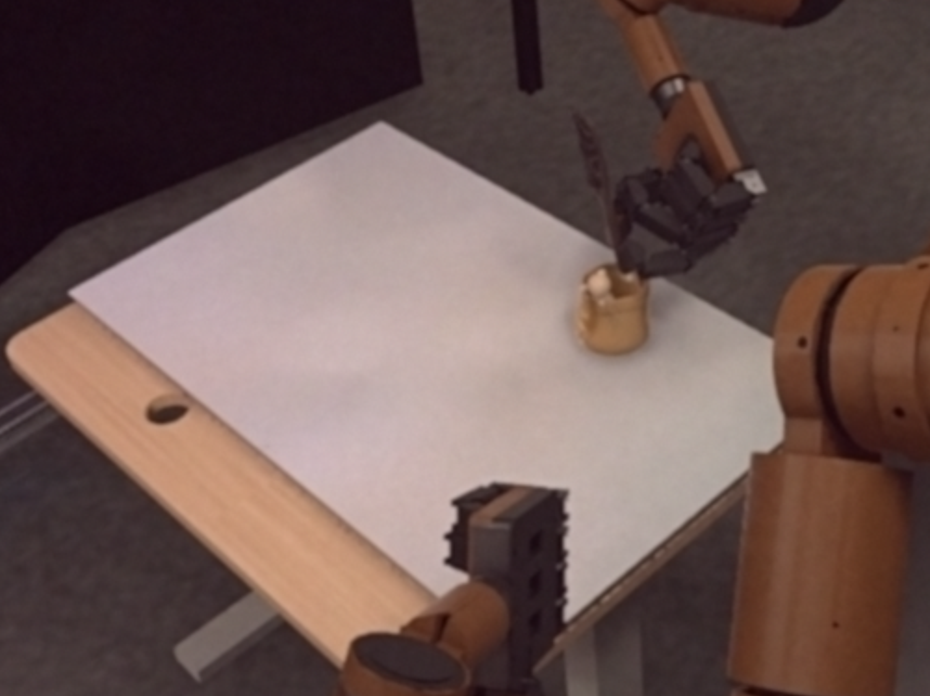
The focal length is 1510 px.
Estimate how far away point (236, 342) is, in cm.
174.5
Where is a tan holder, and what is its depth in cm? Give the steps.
Position in the image: (607, 305)
Opposite edges: (612, 261), (612, 356)
Span in the image = 356 - 261 = 95 px
Real span ≈ 10.8 cm
Depth = focal length × real span / span in the image = 1510 × 10.8 / 95 = 171.7 cm
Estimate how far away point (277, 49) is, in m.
2.98
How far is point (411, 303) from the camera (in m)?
1.78
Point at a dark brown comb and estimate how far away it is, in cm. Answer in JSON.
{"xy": [583, 121], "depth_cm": 156.8}
